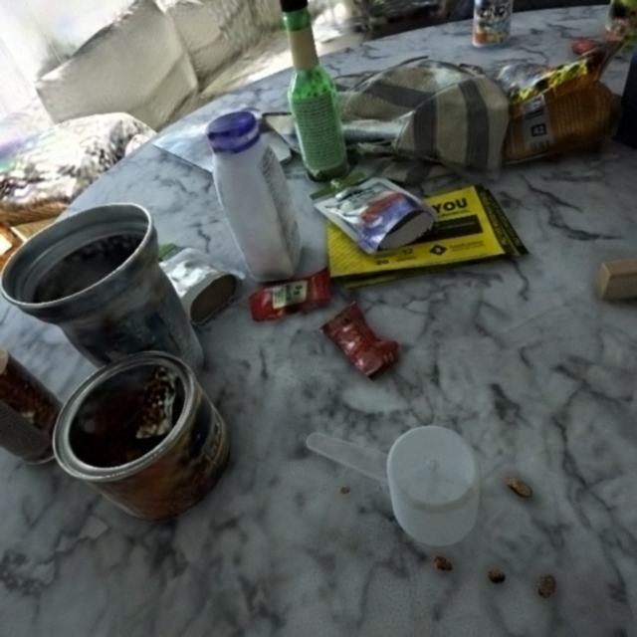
Operator: Would you say the translucent plastic scoop @ column 442, row 507 or the can @ column 100, row 413 is farther from the camera? Use a full sentence.
Robot: Checking the translucent plastic scoop @ column 442, row 507 against the can @ column 100, row 413, the farther from the camera turns out to be the can.
Operator: How far do you reckon the translucent plastic scoop @ column 442, row 507 is from the grey cup @ column 70, row 280? Use a full sentence.
Robot: In the real scene, the translucent plastic scoop @ column 442, row 507 and the grey cup @ column 70, row 280 are separated by 0.277 metres, point to point.
Operator: What's the as-the-crow-flies distance from the spot at pixel column 445, row 245 to the can @ column 100, row 413? Use a full sentence.
Robot: The can @ column 100, row 413 lies at a distance from the spot at pixel column 445, row 245 of about 0.297 metres.
Operator: How far away does the green bottle @ column 323, row 153 sit from the point where this was shot? Use a full sentence.
Robot: The camera sees the green bottle @ column 323, row 153 at a depth of 0.480 metres.
Operator: Can you tell how far the spot at pixel column 466, row 246 is from the camera? Use a full sentence.
Robot: The estimated depth of the spot at pixel column 466, row 246 from the camera is 0.386 metres.
Operator: Quick one: how much further out is the grey cup @ column 70, row 280 than the spot at pixel column 370, row 531? Use a full sentence.
Robot: The grey cup @ column 70, row 280 is farther from the camera than the spot at pixel column 370, row 531 by 0.064 metres.
